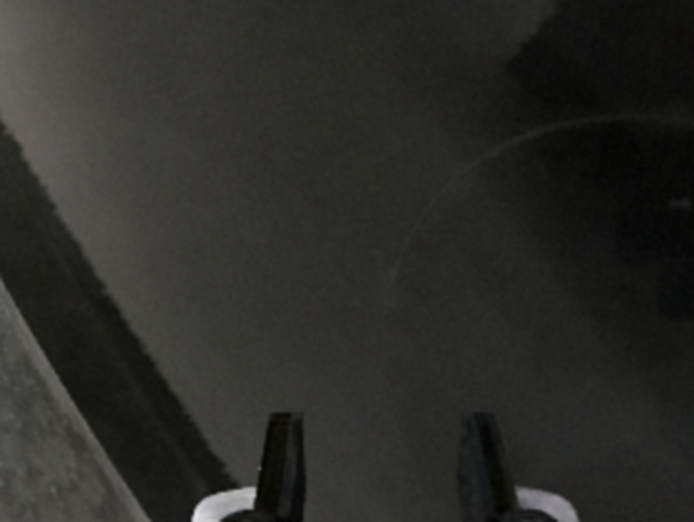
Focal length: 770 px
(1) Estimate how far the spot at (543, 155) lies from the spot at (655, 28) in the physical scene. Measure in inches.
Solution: ~1.9 inches
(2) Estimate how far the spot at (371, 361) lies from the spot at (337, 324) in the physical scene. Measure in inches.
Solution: ~0.8 inches
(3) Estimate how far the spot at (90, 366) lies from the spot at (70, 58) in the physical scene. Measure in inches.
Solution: ~7.9 inches
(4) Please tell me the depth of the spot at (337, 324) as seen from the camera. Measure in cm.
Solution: ~28.3 centimeters
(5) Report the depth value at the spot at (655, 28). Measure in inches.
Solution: ~6.6 inches
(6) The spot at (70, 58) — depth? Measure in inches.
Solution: ~14.2 inches
